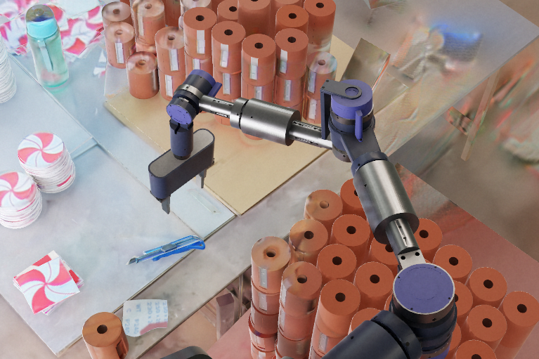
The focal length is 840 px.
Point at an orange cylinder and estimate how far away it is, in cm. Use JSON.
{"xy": [332, 308], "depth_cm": 160.9}
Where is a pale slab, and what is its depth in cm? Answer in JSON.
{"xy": [128, 151], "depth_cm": 207.8}
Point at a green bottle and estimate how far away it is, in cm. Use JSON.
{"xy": [51, 64], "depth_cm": 210.3}
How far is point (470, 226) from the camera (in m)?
2.366
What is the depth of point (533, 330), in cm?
218.9
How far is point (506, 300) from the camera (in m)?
1.665
